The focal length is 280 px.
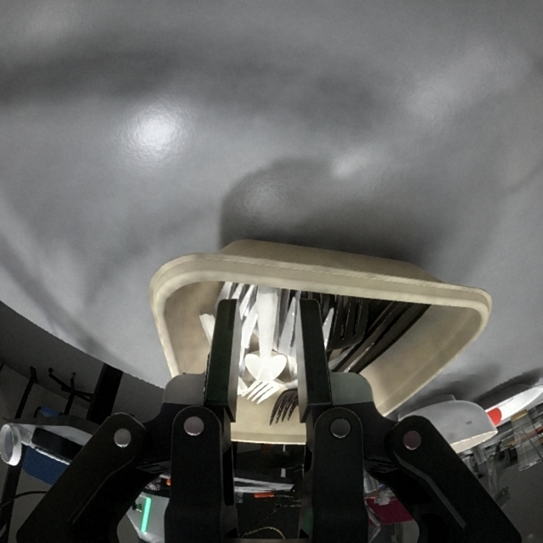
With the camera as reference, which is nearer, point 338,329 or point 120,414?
point 120,414

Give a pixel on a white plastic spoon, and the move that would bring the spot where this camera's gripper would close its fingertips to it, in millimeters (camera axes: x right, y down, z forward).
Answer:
(264, 364), offset (-5, 57, 112)

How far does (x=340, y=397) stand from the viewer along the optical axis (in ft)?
0.226

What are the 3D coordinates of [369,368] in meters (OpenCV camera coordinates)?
(0.074, 0.073, 0.192)

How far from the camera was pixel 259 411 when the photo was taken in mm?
241

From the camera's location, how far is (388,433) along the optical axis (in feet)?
0.190

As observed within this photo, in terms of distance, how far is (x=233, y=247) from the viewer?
114mm

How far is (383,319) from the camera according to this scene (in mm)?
141

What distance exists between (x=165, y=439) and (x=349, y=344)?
0.115 meters

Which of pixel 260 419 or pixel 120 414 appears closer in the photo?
pixel 120 414

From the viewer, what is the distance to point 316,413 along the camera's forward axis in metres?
0.066

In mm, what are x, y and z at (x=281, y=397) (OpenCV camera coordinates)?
(8, 100, 207)

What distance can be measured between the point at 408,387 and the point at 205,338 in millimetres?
131

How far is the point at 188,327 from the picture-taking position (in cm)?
12.6

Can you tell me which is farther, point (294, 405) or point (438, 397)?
point (438, 397)

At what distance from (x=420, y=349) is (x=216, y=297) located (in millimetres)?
122

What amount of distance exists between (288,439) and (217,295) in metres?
0.176

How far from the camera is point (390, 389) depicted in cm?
17.1
